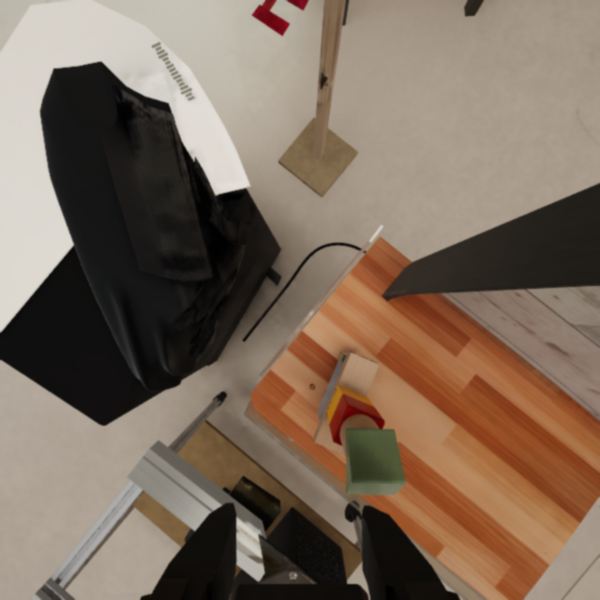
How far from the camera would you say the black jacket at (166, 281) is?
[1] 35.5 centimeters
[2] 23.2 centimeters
[1]

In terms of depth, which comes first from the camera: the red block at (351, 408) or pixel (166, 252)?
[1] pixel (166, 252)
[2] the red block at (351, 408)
[2]

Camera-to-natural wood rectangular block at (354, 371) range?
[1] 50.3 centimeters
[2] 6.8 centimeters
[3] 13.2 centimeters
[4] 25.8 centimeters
[4]

